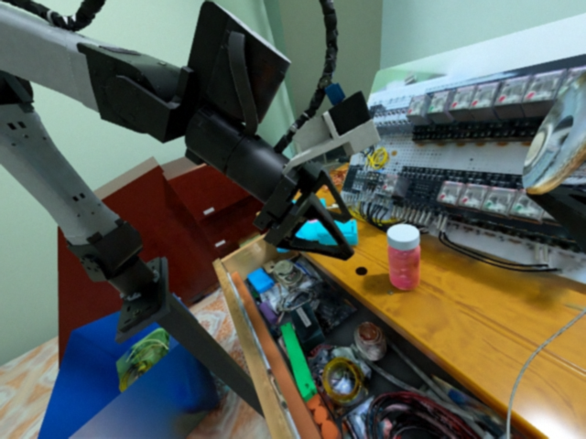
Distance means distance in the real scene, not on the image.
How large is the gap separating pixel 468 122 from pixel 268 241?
0.313 m

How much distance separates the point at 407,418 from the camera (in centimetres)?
26.6

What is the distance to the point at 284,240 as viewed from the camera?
0.686 ft

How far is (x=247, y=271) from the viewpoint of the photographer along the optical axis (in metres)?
0.575

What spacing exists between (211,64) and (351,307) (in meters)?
0.430

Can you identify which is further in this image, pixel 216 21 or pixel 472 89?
pixel 472 89

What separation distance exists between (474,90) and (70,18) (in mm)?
422

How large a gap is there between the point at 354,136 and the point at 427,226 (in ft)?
0.764

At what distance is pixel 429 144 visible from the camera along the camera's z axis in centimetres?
33.2

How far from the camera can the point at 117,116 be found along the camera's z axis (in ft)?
0.631

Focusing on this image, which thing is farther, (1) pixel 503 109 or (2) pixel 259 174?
(1) pixel 503 109

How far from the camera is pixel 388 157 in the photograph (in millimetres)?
387

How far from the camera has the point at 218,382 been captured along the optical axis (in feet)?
2.715

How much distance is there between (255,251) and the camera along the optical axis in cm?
56.6

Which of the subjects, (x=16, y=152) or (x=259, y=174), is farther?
(x=16, y=152)

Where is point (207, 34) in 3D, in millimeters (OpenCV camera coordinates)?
(-67, -144, 158)

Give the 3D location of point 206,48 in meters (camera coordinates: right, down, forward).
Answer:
(-0.070, -0.137, 0.163)
